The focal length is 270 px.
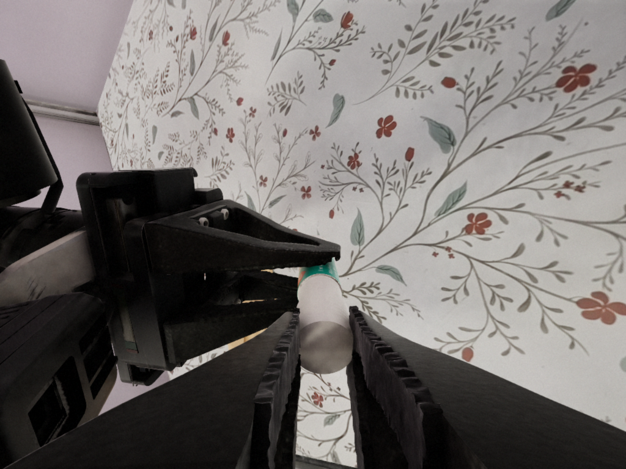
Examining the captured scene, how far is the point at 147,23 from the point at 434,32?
0.456 metres

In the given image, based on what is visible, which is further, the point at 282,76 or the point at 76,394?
the point at 282,76

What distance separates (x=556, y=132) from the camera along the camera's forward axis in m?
0.151

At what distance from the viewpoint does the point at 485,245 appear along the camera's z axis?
0.583ft

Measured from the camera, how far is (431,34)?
0.183 meters

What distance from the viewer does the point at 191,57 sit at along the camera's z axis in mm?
360

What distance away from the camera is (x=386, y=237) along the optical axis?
21.9 centimetres

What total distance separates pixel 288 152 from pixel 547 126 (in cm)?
19.8

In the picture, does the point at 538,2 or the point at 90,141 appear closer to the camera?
the point at 538,2

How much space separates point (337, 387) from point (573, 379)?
18.1cm

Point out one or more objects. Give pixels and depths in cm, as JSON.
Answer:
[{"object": "white cylinder", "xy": [331, 322], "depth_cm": 8.2}]

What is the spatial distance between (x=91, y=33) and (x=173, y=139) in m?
0.296

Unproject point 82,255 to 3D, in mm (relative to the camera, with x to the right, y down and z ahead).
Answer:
(-93, 8, 110)

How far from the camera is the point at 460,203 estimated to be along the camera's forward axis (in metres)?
0.184

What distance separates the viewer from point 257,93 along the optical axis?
0.958 ft

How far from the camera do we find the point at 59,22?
458 millimetres

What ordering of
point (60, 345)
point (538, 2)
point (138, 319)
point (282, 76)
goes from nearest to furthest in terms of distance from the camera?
point (60, 345)
point (138, 319)
point (538, 2)
point (282, 76)

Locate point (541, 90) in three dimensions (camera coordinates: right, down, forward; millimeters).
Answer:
(127, -80, 152)
